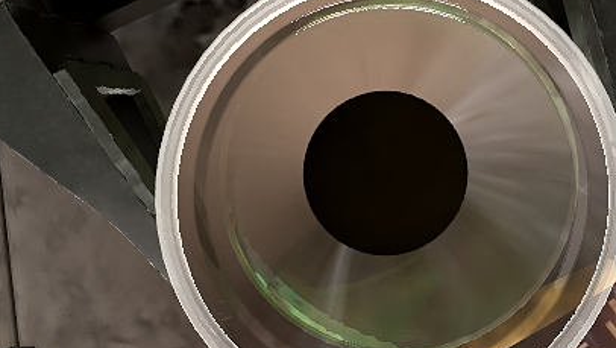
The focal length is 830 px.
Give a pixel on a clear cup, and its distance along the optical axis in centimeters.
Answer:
(366,90), 20.5 centimeters

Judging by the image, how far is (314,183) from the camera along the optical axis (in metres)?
0.209

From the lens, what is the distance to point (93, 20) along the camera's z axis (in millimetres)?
197

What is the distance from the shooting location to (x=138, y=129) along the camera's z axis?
0.199m

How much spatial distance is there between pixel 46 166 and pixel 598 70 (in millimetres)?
109

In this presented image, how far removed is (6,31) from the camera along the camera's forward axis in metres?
0.150

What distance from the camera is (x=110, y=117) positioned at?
163 millimetres

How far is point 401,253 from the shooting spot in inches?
8.18

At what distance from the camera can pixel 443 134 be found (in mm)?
205

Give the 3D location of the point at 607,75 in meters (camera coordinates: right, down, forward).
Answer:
(0.061, -0.020, 0.166)

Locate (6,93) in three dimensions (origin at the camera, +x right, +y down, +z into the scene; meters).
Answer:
(-0.053, -0.014, 0.153)

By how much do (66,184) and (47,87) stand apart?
1.9cm

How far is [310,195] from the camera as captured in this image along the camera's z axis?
209 millimetres
